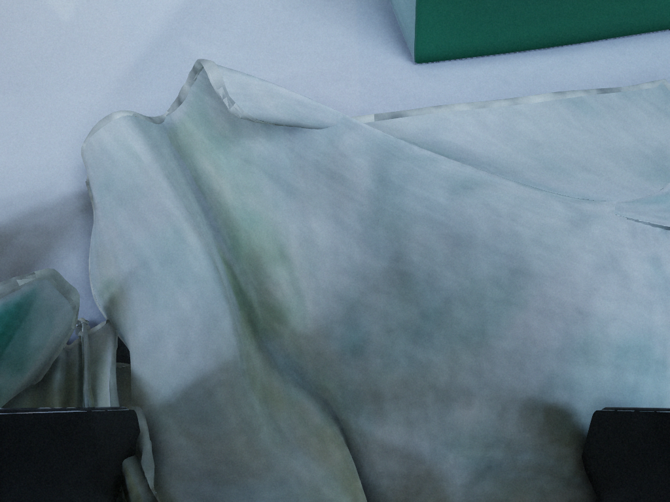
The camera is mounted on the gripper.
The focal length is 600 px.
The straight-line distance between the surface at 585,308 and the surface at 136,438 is 0.082m.
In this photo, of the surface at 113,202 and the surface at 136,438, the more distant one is the surface at 113,202.
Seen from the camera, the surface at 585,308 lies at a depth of 0.111m.
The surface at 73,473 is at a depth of 0.074m.
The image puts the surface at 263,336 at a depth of 0.133m.
